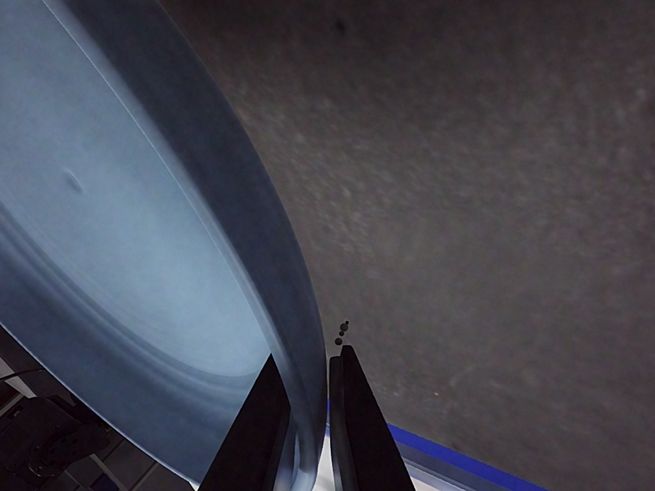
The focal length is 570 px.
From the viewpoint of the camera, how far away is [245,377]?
0.163m

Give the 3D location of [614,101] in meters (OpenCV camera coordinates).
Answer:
(0.078, -0.039, 0.154)

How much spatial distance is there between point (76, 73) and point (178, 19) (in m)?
0.134

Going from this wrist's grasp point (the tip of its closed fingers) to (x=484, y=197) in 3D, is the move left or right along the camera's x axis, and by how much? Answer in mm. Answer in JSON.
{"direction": "right", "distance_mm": 58}

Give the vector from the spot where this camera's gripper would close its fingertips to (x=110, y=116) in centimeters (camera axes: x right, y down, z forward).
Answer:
(-4.3, -4.9, 0.5)

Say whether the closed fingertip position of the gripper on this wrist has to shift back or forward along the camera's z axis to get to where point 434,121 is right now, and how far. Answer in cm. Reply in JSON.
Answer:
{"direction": "forward", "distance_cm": 8.0}

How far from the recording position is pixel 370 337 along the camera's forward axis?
1.008 feet

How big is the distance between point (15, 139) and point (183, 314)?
0.223ft

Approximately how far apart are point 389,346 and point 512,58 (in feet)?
0.580

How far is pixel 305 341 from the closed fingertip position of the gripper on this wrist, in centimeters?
2.8

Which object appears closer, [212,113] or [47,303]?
[212,113]

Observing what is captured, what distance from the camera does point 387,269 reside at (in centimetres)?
26.0

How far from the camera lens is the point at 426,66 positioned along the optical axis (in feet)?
0.594

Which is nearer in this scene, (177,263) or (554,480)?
(177,263)

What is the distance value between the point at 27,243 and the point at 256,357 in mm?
116

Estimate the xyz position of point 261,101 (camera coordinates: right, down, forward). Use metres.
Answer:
(-0.028, -0.060, 0.238)

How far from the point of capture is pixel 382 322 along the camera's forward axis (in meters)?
0.291

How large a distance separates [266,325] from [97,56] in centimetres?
3.9

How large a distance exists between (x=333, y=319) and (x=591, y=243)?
16.2cm

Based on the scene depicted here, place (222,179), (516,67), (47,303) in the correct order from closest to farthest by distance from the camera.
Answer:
(222,179) < (516,67) < (47,303)

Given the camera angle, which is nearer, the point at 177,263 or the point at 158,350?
the point at 177,263

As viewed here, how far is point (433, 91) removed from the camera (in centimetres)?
18.5

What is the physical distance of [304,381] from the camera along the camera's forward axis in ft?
0.278

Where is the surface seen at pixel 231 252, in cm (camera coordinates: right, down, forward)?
(-1.2, 0.1, 7.0)

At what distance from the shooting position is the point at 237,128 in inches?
3.20

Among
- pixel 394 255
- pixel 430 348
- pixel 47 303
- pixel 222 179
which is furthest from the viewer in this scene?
pixel 430 348

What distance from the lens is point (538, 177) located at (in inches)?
7.19
